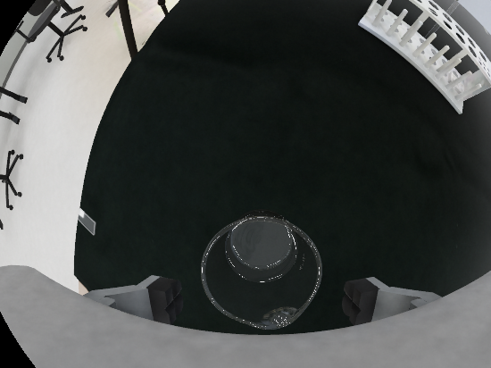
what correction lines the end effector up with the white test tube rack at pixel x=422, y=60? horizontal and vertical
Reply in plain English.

Move 25.9 cm to the right and 26.2 cm up to align with the white test tube rack.

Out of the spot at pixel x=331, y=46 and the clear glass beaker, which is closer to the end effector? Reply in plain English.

It would be the clear glass beaker.

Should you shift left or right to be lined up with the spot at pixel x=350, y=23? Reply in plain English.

Right, no doubt.

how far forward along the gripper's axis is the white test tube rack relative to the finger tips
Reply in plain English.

10.5 cm in the pointing direction.

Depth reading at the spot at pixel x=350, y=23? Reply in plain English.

Estimated at 22.0 cm.

